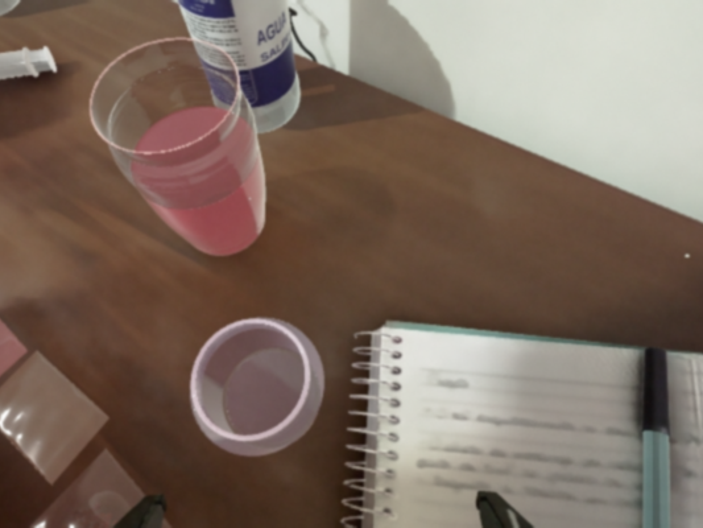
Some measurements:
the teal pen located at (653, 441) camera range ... 204 millimetres
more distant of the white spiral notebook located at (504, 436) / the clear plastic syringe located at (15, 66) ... the clear plastic syringe
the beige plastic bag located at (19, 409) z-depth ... 232 millimetres
